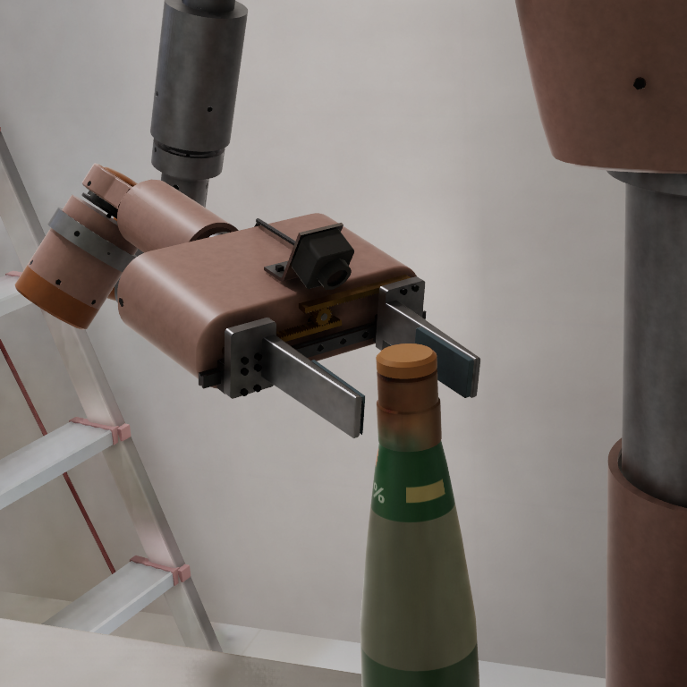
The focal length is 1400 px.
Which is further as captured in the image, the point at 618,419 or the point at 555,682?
the point at 555,682

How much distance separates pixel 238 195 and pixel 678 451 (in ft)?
4.122

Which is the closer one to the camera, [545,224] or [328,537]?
[545,224]

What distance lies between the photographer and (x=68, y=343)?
6.489ft

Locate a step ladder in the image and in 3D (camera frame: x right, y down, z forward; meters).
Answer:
(150, 530), at (-0.279, 0.271, 2.027)

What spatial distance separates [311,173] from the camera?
205.8cm

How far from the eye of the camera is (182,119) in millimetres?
1118

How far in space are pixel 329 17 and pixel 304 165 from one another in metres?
0.219

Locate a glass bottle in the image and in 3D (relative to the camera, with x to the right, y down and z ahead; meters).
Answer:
(409, 639), at (0.033, 0.150, 0.713)

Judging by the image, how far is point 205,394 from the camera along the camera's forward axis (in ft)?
7.395

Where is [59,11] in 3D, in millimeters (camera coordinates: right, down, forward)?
(-427, -499, 2105)

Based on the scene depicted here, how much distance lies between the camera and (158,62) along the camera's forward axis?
1118 millimetres

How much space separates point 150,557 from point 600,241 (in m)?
0.791

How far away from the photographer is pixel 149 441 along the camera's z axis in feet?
7.621

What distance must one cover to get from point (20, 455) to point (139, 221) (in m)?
1.149

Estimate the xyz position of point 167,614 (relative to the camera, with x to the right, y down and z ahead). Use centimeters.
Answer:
(-30.6, 47.2, 243.8)

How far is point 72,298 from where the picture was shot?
87.5 cm

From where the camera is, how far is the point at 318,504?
2.254 m

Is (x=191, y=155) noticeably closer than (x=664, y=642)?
No
